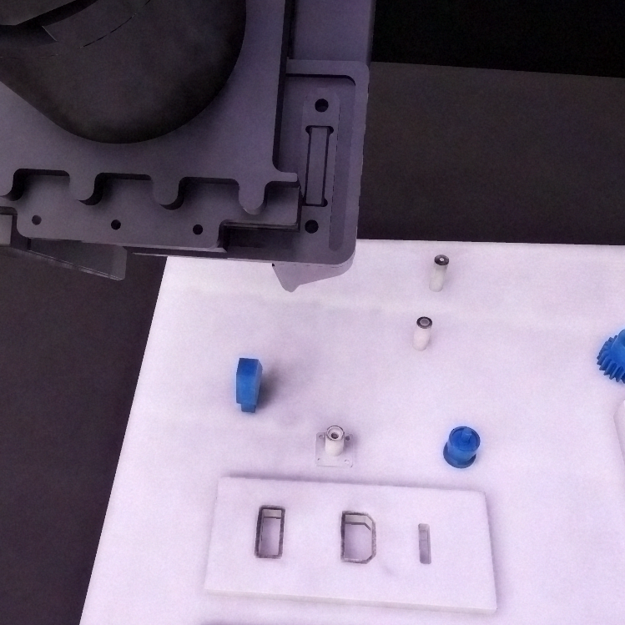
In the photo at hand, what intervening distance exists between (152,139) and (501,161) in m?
0.350

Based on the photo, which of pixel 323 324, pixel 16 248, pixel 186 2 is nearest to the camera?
pixel 186 2

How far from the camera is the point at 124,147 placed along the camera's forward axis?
0.158m

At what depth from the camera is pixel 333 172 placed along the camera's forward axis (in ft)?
0.565

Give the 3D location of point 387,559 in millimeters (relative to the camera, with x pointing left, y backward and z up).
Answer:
(-31, -281, -102)

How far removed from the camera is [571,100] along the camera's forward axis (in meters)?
0.505

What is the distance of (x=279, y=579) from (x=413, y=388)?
0.117 metres

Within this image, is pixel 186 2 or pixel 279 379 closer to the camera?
pixel 186 2

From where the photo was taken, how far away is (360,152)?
0.564 ft

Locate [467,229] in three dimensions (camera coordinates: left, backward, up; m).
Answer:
(-0.092, -0.425, 0.049)

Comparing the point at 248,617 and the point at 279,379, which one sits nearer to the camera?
the point at 248,617

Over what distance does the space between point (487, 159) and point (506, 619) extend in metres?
0.295

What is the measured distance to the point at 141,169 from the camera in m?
0.158

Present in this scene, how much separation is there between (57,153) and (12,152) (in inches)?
0.44

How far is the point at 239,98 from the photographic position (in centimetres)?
15.7

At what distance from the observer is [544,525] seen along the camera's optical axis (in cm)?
30.0

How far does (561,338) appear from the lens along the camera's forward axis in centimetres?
36.4
